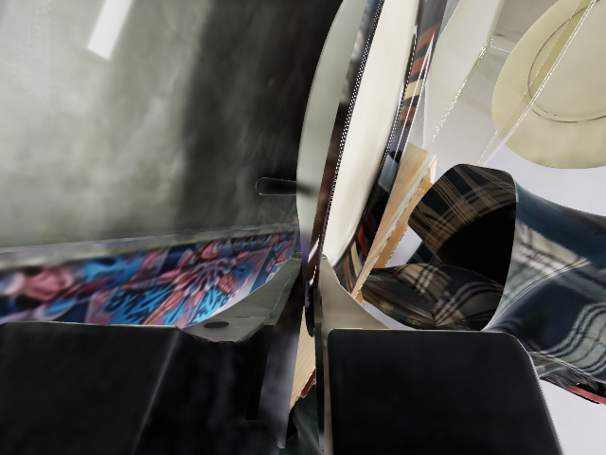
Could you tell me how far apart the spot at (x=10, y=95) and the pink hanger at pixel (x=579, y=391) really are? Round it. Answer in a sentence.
The segment joining the spot at (x=10, y=95) and the pink hanger at pixel (x=579, y=391) has a length of 74 cm.

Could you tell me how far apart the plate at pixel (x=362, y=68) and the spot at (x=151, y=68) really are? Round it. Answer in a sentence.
The segment joining the plate at pixel (x=362, y=68) and the spot at (x=151, y=68) has a length of 6 cm.

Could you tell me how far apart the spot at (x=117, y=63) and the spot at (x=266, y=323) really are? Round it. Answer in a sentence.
The segment joining the spot at (x=117, y=63) and the spot at (x=266, y=323) has a length of 7 cm.

